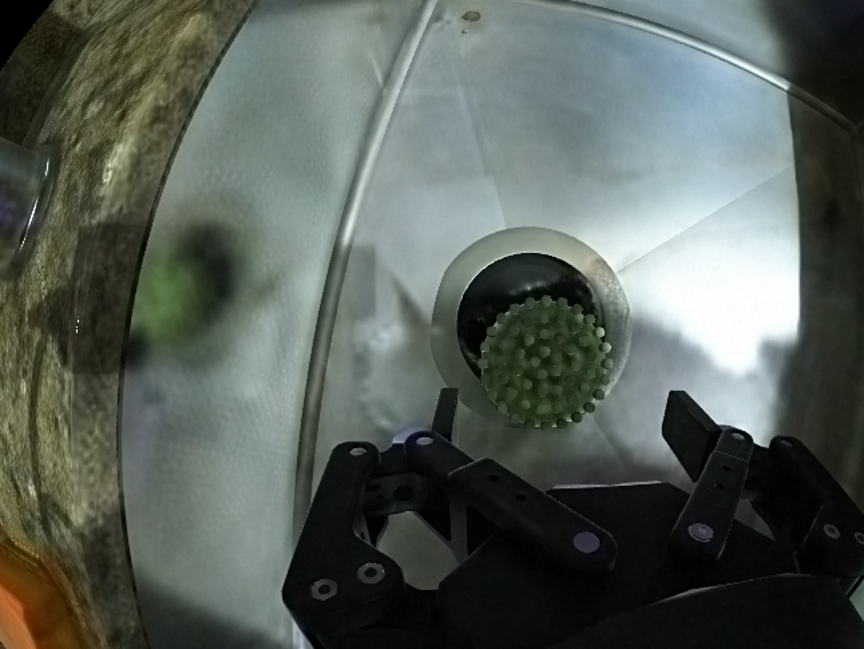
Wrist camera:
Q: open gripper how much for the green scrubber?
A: Around 6.1 cm.
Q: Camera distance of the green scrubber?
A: Around 18.8 cm.
